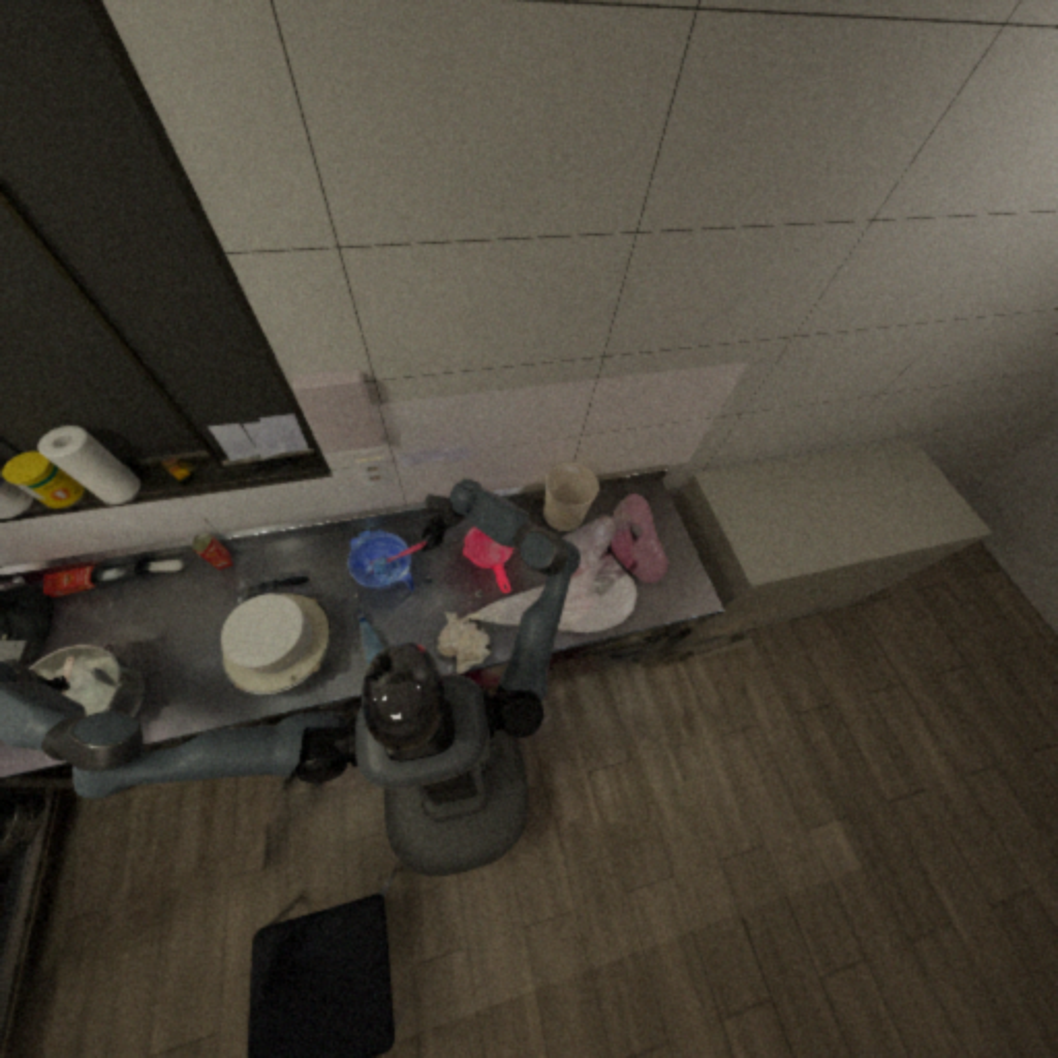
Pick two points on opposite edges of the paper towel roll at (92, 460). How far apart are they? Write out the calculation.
Physical span ~ 11.0 cm
Edges: (77, 481), (103, 446)
Span in pixels = sqrt((103 - 77)**2 + (481 - 446)**2) = 44 px
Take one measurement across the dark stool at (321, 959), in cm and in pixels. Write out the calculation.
Physical span ~ 39.7 cm
Edges: (252, 959), (387, 959)
Span in pixels = 387 - 252 = 135 px
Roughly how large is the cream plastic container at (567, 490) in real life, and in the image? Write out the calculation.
Physical span ~ 24.4 cm
Edges: (569, 530), (573, 463)
Span in pixels = sqrt((573 - 569)**2 + (530 - 463)**2) = 67 px
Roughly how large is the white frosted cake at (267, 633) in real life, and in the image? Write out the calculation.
Physical span ~ 22.2 cm
Edges: (229, 614), (305, 652)
Span in pixels = sqrt((305 - 229)**2 + (652 - 614)**2) = 85 px
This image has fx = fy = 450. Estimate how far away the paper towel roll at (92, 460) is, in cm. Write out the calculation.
Distance = focal length * physical span / span in pixels = 450 * 11.0 / 44 = 112.5 cm
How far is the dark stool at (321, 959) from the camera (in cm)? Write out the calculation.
Distance = focal length * physical span / span in pixels = 450 * 39.7 / 135 = 132.3 cm
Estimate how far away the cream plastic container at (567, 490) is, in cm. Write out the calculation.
Distance = focal length * physical span / span in pixels = 450 * 24.4 / 67 = 163.9 cm
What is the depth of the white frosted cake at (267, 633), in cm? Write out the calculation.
Distance = focal length * physical span / span in pixels = 450 * 22.2 / 85 = 117.5 cm
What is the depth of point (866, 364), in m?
1.562
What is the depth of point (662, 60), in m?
0.732
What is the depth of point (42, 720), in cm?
80.9
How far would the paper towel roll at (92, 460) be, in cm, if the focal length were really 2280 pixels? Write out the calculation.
Distance = focal length * physical span / span in pixels = 2280 * 11.0 / 44 = 570.0 cm
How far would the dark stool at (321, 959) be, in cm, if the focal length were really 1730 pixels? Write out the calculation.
Distance = focal length * physical span / span in pixels = 1730 * 39.7 / 135 = 508.7 cm
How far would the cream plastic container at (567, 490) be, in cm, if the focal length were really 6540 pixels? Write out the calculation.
Distance = focal length * physical span / span in pixels = 6540 * 24.4 / 67 = 2381.7 cm
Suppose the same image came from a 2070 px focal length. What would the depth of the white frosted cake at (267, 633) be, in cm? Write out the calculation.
Distance = focal length * physical span / span in pixels = 2070 * 22.2 / 85 = 540.6 cm
